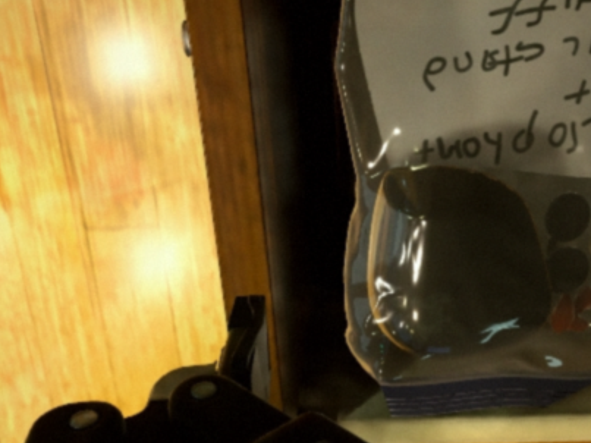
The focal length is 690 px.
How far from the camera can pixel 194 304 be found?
4.253 feet

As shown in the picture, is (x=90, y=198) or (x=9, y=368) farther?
(x=9, y=368)

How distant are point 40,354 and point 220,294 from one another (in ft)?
1.263

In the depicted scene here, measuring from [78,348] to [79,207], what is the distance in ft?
0.954

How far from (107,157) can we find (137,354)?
0.391 metres

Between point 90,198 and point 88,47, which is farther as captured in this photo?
point 90,198

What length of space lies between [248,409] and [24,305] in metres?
1.323

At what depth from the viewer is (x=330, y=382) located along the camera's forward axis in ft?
0.924

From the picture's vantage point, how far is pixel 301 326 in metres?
0.296

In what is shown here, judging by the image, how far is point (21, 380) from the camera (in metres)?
1.384

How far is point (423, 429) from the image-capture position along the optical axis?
254 mm

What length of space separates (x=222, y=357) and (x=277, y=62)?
149 millimetres

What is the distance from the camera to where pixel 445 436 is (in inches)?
10.01

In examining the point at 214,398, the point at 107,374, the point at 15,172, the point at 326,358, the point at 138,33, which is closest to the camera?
the point at 214,398

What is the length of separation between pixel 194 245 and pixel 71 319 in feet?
0.953

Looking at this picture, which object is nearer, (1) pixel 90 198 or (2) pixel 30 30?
(2) pixel 30 30

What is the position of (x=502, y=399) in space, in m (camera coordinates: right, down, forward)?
(0.077, 0.067, 0.254)

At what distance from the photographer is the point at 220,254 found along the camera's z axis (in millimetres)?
211

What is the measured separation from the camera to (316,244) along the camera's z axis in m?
0.351

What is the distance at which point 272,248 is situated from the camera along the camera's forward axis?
21.9cm

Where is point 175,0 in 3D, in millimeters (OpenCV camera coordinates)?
(-190, -350, 1111)

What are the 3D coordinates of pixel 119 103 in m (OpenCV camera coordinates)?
(-0.295, -0.198, 1.175)

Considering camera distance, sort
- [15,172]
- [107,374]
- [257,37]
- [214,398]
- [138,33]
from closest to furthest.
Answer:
1. [214,398]
2. [257,37]
3. [138,33]
4. [15,172]
5. [107,374]
